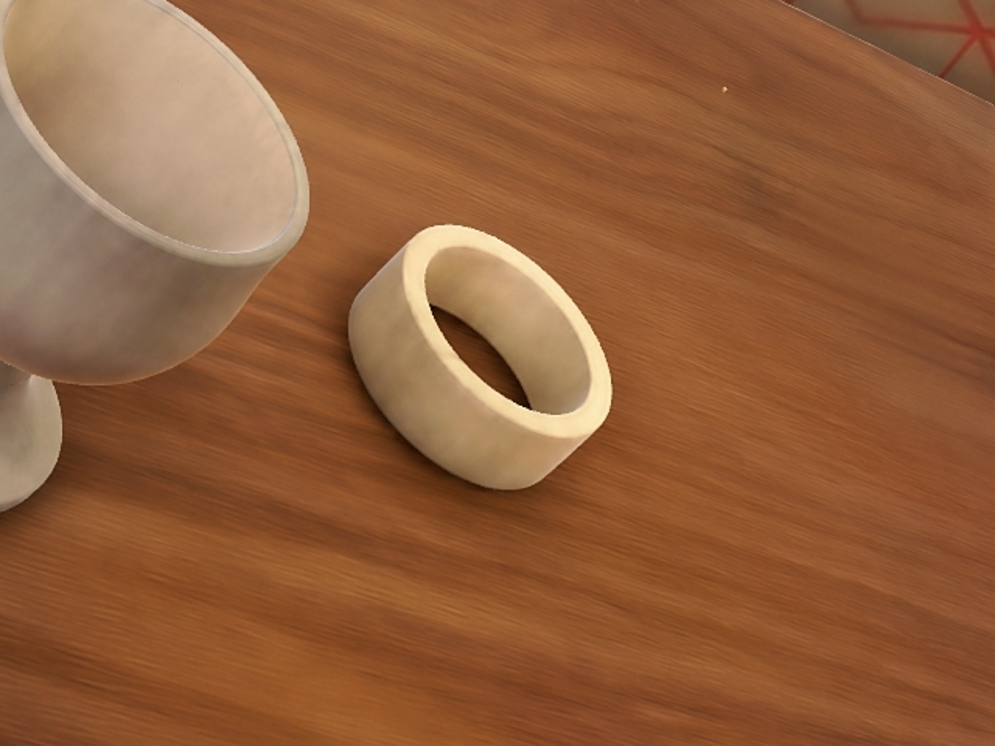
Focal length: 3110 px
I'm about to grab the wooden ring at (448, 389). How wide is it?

40 mm.

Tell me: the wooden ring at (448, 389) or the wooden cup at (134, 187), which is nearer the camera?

The wooden cup.

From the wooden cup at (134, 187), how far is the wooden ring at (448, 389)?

81 mm.

